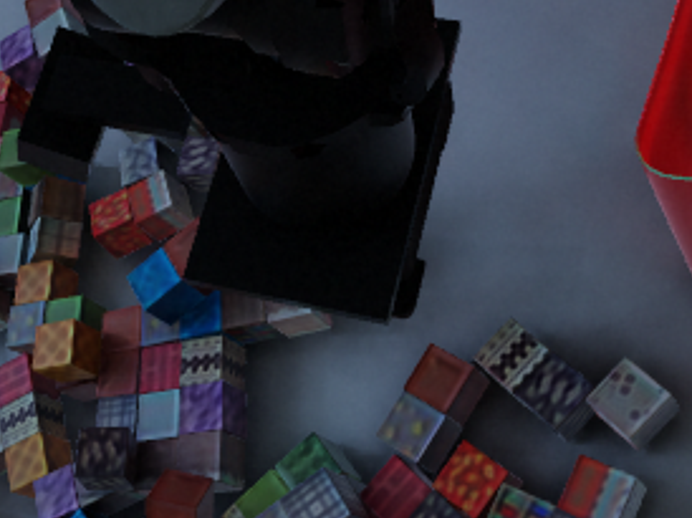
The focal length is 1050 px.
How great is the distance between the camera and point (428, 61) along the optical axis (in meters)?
0.23

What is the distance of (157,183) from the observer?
470 millimetres

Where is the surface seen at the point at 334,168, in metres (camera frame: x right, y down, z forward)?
(-0.003, -0.024, 0.281)

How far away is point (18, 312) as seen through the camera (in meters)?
0.47

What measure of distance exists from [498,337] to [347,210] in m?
0.10

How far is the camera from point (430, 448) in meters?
0.38

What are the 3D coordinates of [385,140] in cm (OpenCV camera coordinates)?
(1.0, -3.2, 28.7)

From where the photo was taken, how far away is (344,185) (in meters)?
0.29

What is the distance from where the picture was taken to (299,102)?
0.861 feet

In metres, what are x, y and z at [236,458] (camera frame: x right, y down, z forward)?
(-0.044, 0.080, 0.417)

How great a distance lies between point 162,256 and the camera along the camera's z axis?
16.83 inches

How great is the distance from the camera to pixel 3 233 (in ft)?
1.63

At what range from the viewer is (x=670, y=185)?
0.930 feet
